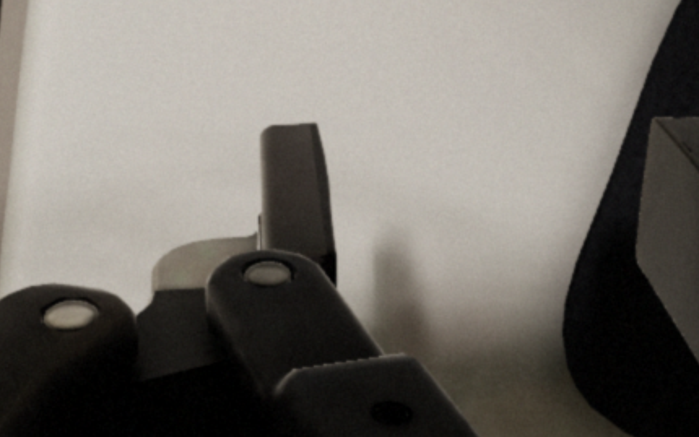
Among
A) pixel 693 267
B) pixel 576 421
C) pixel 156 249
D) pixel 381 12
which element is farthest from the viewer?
pixel 576 421

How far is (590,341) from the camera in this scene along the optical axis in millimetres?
318

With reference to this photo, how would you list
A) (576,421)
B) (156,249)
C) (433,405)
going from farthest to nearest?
(576,421)
(156,249)
(433,405)

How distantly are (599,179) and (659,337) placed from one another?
0.041 meters

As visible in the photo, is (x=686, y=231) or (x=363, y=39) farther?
(x=363, y=39)

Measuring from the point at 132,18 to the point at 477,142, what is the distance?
86 mm

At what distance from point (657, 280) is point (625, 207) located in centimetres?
14.2

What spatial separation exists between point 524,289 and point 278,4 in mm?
97

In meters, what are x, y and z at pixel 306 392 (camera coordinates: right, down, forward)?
(-0.003, 0.013, 0.099)

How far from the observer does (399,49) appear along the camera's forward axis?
0.298 meters

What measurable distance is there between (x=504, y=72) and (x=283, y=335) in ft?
0.655

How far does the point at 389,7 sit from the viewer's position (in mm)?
294

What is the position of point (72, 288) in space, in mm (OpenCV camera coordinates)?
(-26, 7, 120)

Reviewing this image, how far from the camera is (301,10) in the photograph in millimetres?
292

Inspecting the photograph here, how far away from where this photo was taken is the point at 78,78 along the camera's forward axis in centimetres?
29.5

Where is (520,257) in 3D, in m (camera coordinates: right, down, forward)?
(0.042, 0.010, 0.326)

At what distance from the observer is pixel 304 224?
13.7 centimetres

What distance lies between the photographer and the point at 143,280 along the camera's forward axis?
0.321 meters

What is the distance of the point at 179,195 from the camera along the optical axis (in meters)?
0.311

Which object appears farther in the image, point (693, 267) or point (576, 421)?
point (576, 421)

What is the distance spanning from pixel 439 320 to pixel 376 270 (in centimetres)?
2.2

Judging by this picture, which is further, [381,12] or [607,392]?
[607,392]

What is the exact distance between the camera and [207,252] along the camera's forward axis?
0.138m
